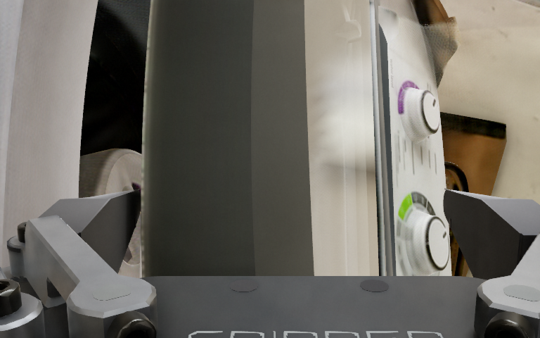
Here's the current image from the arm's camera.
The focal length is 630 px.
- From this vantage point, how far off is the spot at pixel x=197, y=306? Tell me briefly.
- About 9.0 cm from the camera.
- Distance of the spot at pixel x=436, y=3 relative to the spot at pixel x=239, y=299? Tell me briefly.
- Straight line: 66.1 cm.
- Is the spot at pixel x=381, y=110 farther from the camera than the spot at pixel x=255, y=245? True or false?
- True
